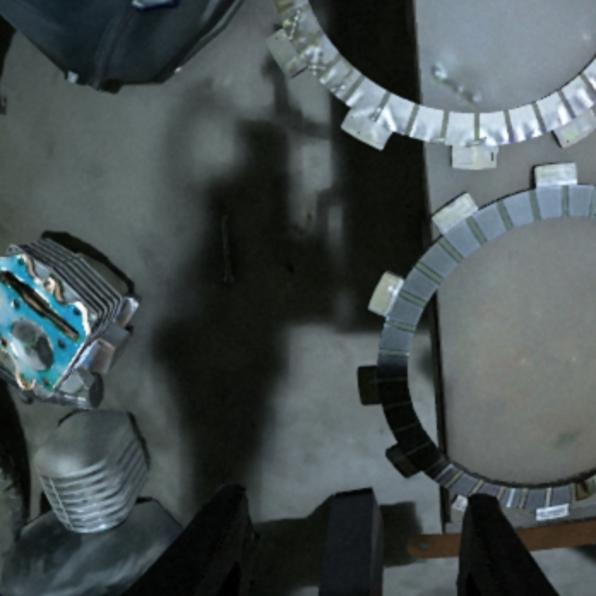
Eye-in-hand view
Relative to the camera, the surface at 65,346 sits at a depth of 434 millimeters.
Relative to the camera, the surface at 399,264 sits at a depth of 478 millimeters.
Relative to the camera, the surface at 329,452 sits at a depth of 553 millimeters.
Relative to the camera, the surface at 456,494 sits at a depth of 173 millimeters.
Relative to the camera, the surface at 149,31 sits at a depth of 354 millimeters.
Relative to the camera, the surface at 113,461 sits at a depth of 505 millimeters.
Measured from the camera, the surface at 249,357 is 531 millimeters away.
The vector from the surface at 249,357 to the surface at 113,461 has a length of 171 millimeters.
